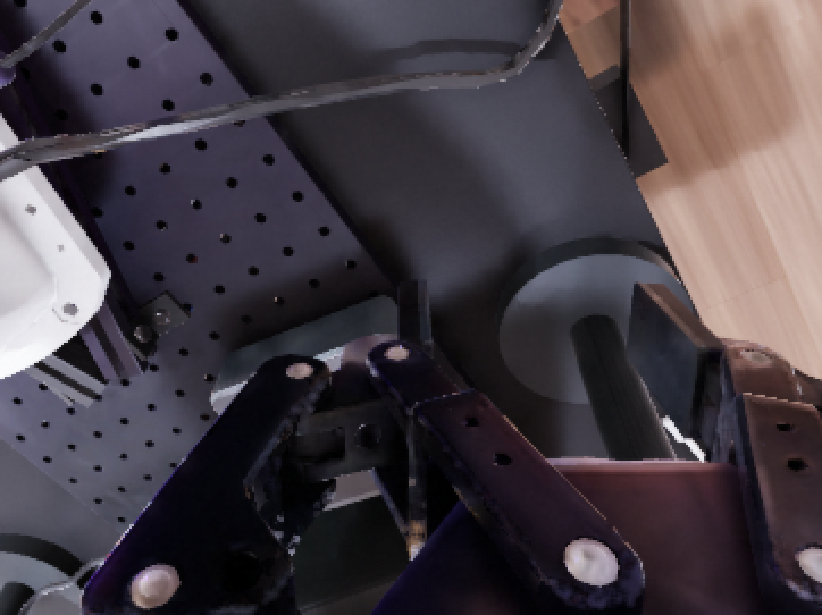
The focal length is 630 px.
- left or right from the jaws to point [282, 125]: Left
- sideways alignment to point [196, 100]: 0.135 m to the left
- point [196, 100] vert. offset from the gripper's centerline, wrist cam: 0.036 m up
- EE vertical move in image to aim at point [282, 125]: Up
